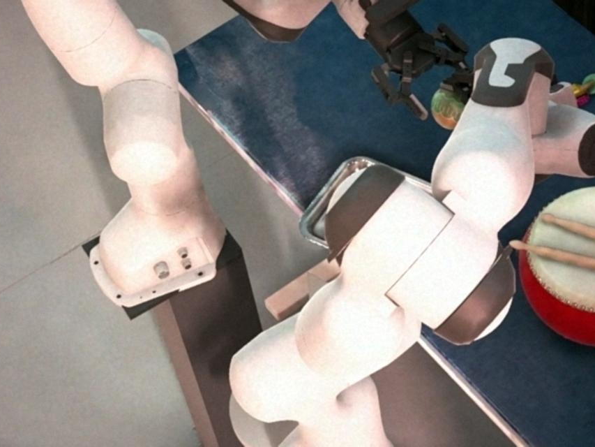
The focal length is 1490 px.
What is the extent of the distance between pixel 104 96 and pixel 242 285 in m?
0.476

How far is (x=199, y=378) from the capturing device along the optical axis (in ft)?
8.446

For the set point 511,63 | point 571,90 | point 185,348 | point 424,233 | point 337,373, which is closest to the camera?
point 424,233

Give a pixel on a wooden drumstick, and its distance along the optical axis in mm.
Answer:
[571, 258], 2125 mm

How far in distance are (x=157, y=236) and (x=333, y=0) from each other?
0.448m

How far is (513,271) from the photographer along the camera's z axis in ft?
5.107

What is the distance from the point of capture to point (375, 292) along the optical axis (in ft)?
5.122

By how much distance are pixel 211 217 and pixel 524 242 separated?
493 millimetres

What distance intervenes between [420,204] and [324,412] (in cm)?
42.2

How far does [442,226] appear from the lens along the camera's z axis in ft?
5.012

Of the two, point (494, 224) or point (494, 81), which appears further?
point (494, 81)

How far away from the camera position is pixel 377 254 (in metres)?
1.527

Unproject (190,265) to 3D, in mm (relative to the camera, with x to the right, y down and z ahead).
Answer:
(-169, 65, 2333)

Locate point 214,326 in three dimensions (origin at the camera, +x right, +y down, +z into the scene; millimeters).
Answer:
(-139, 173, 2491)

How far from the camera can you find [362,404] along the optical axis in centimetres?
192.0

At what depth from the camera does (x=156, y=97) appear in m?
2.079

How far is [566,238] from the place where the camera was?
2165 millimetres

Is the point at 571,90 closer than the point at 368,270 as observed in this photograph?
No
